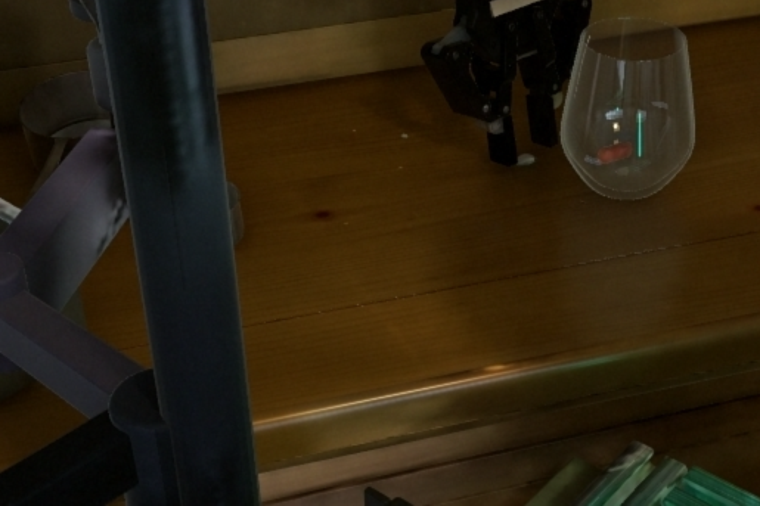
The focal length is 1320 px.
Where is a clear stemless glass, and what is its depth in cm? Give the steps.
Position in the image: (617, 78)
Edge pixels: (627, 16), (627, 198)
Size in pixels = 198 - 16 = 182 px
Real size ≈ 12.3 cm
Depth = focal length · real size / size in pixels = 1320 · 12.3 / 182 = 89.2 cm
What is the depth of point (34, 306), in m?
0.571
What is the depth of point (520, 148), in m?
0.961
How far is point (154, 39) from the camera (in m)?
0.385
